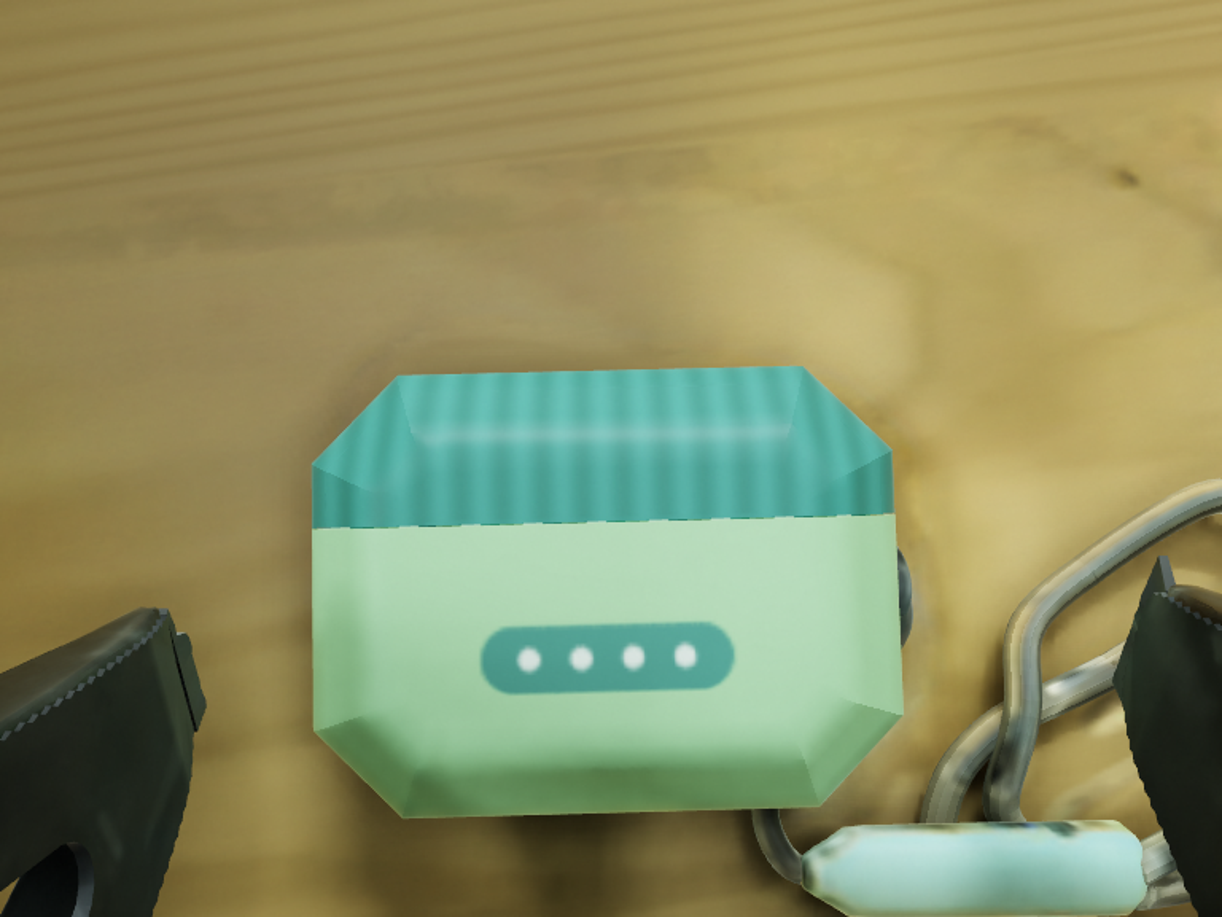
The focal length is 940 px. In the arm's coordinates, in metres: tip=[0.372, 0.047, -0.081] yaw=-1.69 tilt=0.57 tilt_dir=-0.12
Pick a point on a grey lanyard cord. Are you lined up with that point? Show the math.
Grey lanyard cord: pixel (1055, 696)
Spot straight below the gripper: (660, 640)
Offset right in the picture ≈ 0.046 m
Offset up in the picture ≈ -0.010 m
Picture right, in the arm's axes = (cos(yaw), sin(yaw)) = (cos(-1.69), sin(-1.69)) = (-0.119, -0.993)
Picture up, in the arm's axes = (-sin(yaw), cos(yaw)) = (0.993, -0.119)
Move = offset right × picture right + offset up × picture up = 0.046 × (-0.119, -0.993) + (-0.010) × (0.993, -0.119) = (-0.015, -0.044) m
New position = tip + move = (0.372, 0.047) + (-0.015, -0.044) = (0.357, 0.003) m
Length of the move = √((-0.015)² + (-0.044)²) = 0.046 m
Lined up (within 0.02 m)? 0.046 ≥ 0.02, so no
